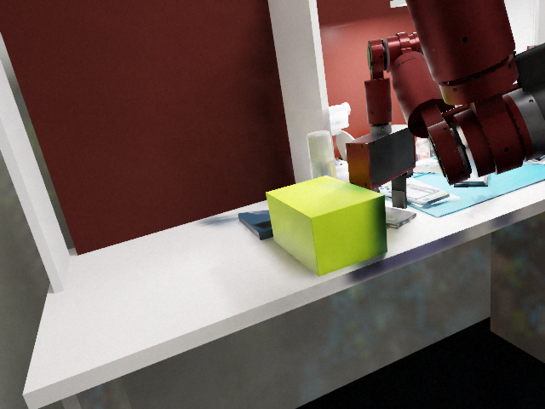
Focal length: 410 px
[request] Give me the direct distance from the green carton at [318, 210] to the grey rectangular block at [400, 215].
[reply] 0.232 meters.
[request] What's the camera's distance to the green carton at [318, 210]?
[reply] 0.618 meters.
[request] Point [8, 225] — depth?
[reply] 0.905 meters.
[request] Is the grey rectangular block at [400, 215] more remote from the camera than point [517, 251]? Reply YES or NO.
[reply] NO.
